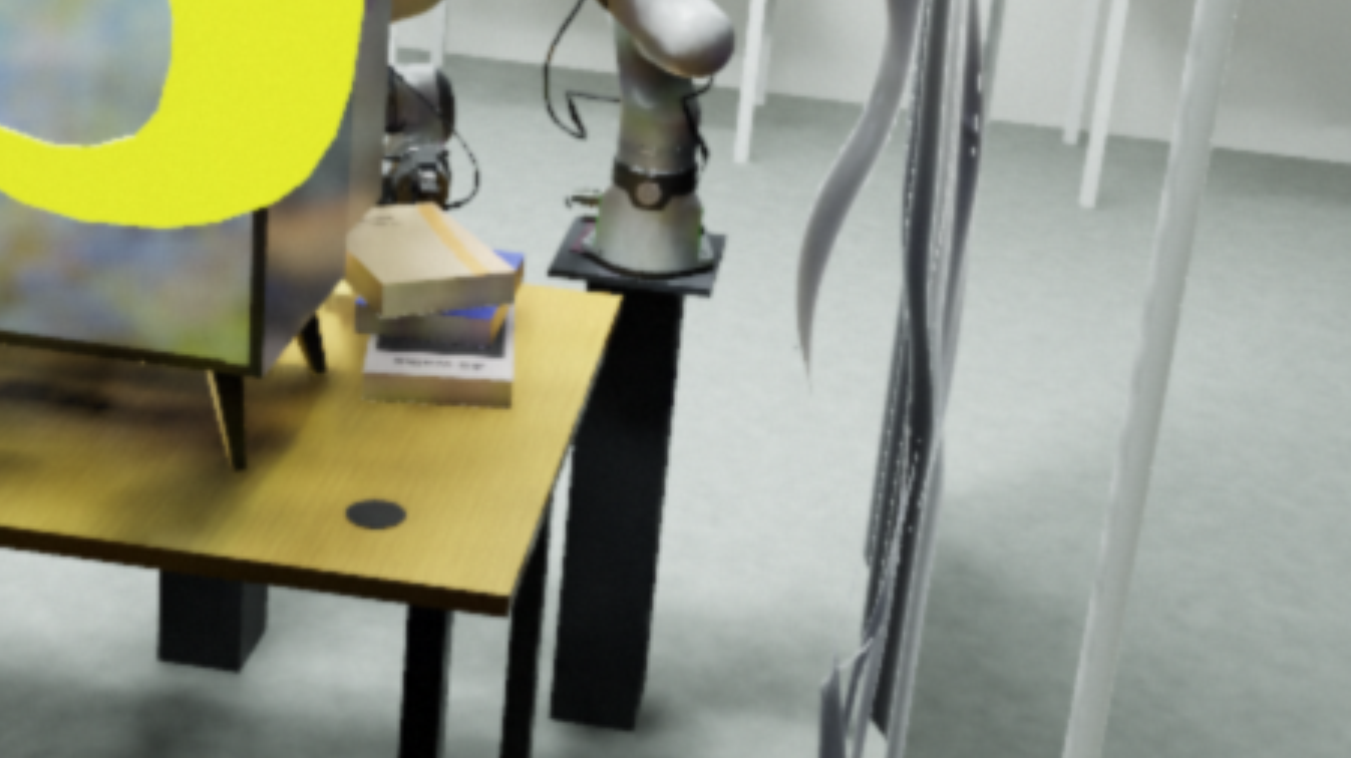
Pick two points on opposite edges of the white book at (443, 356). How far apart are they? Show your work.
Actual size ~ 17.3 cm
Endpoints: (367, 356), (514, 356)
Apparent size = 514 - 367 = 147 px
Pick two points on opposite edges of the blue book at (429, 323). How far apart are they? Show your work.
Actual size ~ 17.3 cm
Endpoints: (355, 320), (499, 326)
Apparent size = sqrt((499 - 355)**2 + (326 - 320)**2) = 144 px
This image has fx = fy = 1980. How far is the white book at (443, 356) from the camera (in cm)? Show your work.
Depth = focal length * actual size / apparent size = 1980 * 17.3 / 147 = 233.0 cm
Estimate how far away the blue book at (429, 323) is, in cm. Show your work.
Depth = focal length * actual size / apparent size = 1980 * 17.3 / 144 = 237.9 cm
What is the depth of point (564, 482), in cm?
376.7
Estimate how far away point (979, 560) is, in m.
3.626
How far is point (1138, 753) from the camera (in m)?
3.072
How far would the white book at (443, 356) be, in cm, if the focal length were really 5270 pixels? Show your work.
Depth = focal length * actual size / apparent size = 5270 * 17.3 / 147 = 620.2 cm
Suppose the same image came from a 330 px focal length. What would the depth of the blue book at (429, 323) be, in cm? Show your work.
Depth = focal length * actual size / apparent size = 330 * 17.3 / 144 = 39.6 cm
